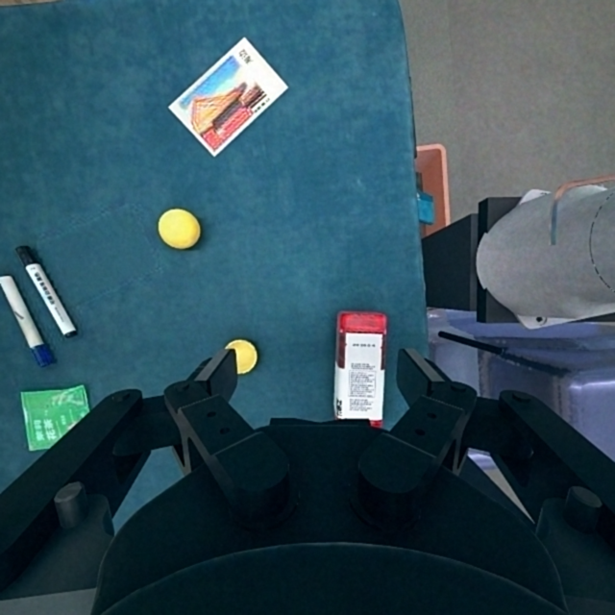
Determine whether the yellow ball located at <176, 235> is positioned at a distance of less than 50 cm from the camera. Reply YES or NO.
YES.
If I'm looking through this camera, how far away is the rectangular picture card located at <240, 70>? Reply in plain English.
In this image, the depth of the rectangular picture card located at <240, 70> is roughly 38.6 cm.
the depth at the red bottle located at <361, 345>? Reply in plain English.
The depth of the red bottle located at <361, 345> is 34.2 cm.
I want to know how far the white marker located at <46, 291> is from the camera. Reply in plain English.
From where the picture was taken, the white marker located at <46, 291> is about 39.1 cm away.
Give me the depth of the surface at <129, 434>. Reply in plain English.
The surface at <129, 434> has a depth from the camera of 9.4 cm.
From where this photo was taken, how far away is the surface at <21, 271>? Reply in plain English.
The range from the camera to the surface at <21, 271> is 40.4 cm.
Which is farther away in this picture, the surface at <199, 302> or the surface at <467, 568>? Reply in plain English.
Of the surface at <199, 302> and the surface at <467, 568>, the one with the larger depth is the surface at <199, 302>.
